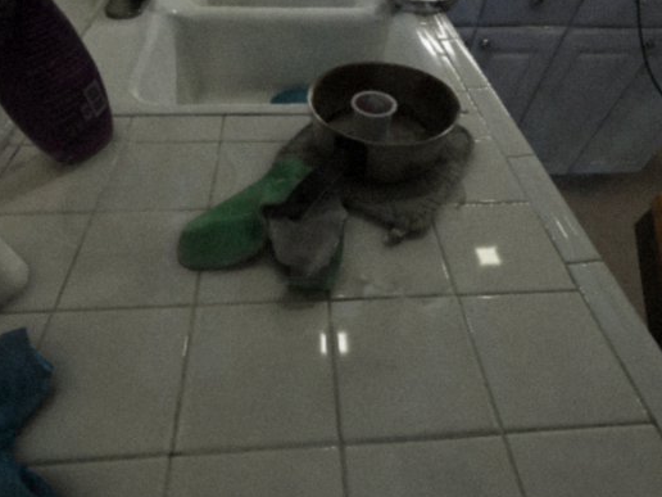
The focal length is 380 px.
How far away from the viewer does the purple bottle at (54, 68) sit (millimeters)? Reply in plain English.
The camera is separated from the purple bottle at (54, 68) by 351 millimetres.
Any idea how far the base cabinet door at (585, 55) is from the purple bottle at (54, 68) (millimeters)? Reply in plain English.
Measured point to point, the base cabinet door at (585, 55) and the purple bottle at (54, 68) are 1575 millimetres apart.
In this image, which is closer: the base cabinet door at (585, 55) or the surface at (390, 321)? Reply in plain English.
In the depth comparison of the base cabinet door at (585, 55) and the surface at (390, 321), the closer one is the surface at (390, 321).
